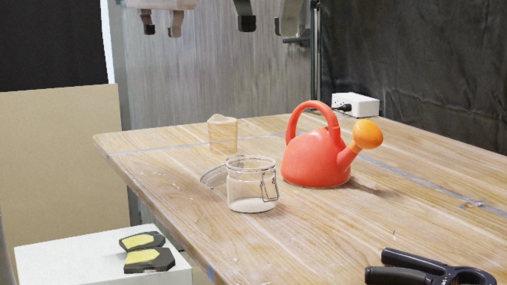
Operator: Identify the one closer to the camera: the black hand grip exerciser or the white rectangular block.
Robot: The black hand grip exerciser
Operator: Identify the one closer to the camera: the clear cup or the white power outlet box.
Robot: The clear cup
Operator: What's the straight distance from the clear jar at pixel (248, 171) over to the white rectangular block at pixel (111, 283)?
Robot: 4.1 ft
